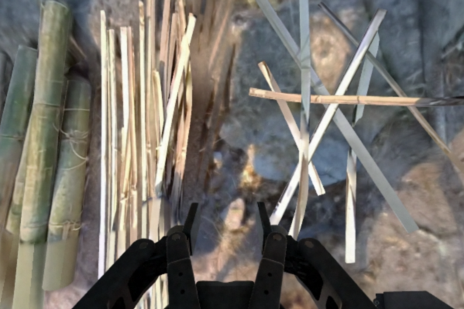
**what is distance of the point at (304, 190) to the camera
A rough figure will do.**
Roughly 54 cm.

**what is distance of the point at (307, 137) to the camera
A rough figure will do.**
Roughly 54 cm.

**How far laterally do the gripper fingers have to travel to be aligned with the point at (304, 190)? A rough figure will do.**
Right: 21 cm.

**Is the point at (307, 137) leftward or rightward of the gripper?**
Right.

